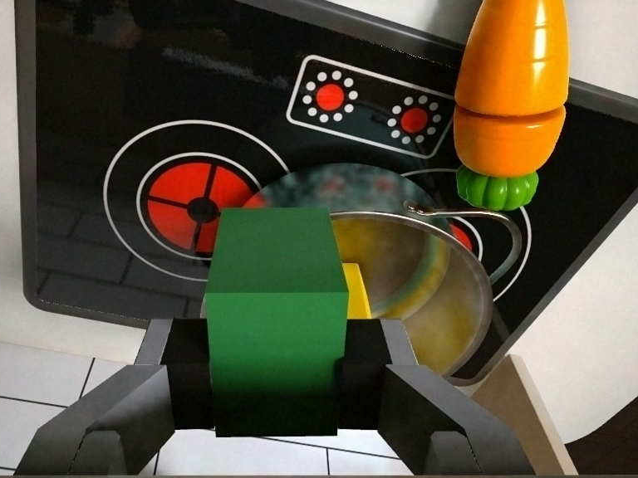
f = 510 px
1. Where along the depth axis is the green block near <291, 361>, counting from the camera in centimeters? Roughly is fine.
10
2. Where along the depth axis is the carrot near <512, 31>, counting from the camera in centimeters? Roughly is fine.
17
3. Where along the depth axis is the spot at pixel <531, 348>, counting from the camera in centimeters? Roughly is fine.
32
4. Where along the depth axis is the spot at pixel <453, 227>, counting from the camera in centimeters? Roughly is fine.
25
